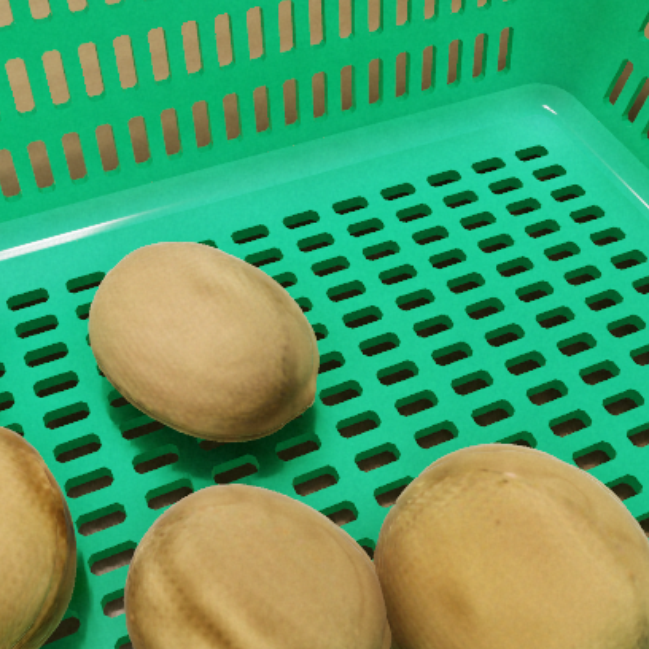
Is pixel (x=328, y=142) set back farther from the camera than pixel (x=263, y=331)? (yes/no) Yes.
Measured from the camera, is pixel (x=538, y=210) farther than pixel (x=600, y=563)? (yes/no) Yes.
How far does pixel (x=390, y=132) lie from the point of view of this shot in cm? It's 21.2 cm away.
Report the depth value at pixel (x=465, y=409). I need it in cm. Its depth is about 17.0 cm.
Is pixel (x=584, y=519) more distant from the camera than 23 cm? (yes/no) No.
